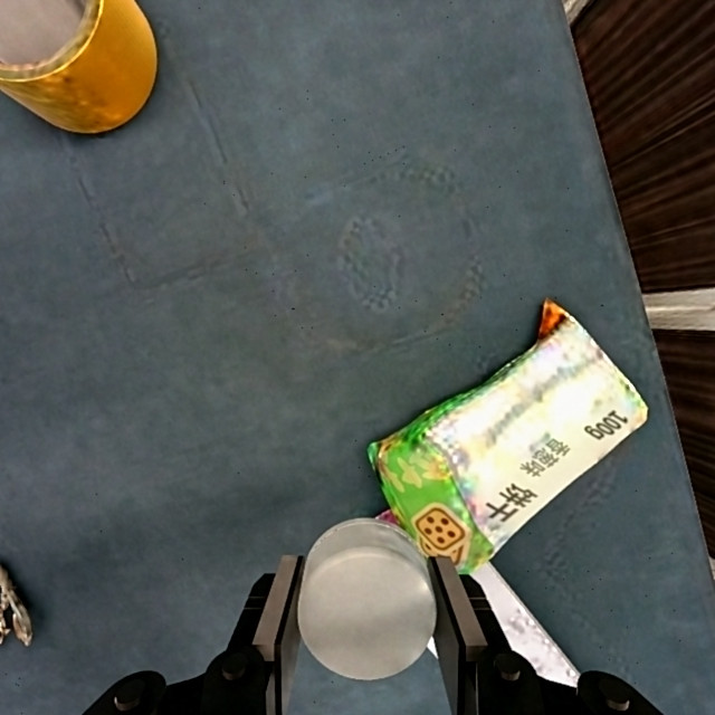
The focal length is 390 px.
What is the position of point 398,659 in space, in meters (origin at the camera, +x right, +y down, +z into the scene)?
(0.012, 0.087, 0.111)

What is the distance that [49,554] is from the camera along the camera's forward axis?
267mm

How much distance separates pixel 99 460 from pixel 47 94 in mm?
216

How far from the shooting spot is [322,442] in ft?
0.87

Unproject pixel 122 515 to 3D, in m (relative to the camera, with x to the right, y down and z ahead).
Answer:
(-0.162, 0.109, 0.266)

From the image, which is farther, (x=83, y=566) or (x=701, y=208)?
(x=701, y=208)

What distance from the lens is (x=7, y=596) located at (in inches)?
10.37

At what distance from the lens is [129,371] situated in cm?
25.6

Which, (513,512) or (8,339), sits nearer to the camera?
(513,512)

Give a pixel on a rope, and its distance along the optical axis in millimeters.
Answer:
[27,628], 263 millimeters

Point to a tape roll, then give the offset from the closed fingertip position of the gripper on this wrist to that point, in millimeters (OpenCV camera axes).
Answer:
(102, 63), offset (-134, -225, 79)

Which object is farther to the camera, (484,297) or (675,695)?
(675,695)

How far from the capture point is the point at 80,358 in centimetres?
25.4

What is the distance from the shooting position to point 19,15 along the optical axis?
17.4 cm

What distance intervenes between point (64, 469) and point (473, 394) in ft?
0.90

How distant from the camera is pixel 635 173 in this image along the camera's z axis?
0.70 meters

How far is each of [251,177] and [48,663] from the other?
36.8 centimetres

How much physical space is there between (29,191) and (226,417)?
0.19 metres

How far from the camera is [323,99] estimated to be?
0.797 ft
